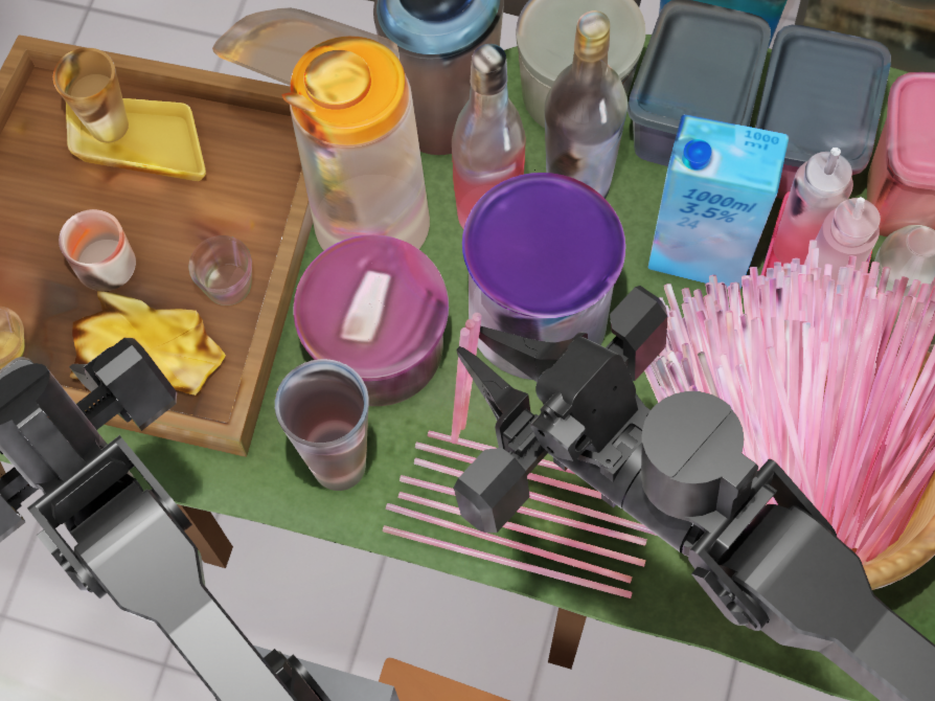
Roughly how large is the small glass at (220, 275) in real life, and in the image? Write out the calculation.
True size ≈ 6.9 cm
Opposite edges: (220, 235), (220, 304)
Size in pixels = 304 - 235 = 69 px
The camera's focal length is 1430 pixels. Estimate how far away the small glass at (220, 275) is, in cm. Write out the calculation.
Depth = focal length · true size / size in pixels = 1430 · 6.9 / 69 = 143.0 cm
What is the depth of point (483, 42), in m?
1.328
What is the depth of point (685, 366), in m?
1.171
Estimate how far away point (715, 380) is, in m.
1.214
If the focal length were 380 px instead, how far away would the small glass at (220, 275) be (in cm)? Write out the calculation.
Depth = focal length · true size / size in pixels = 380 · 6.9 / 69 = 38.0 cm
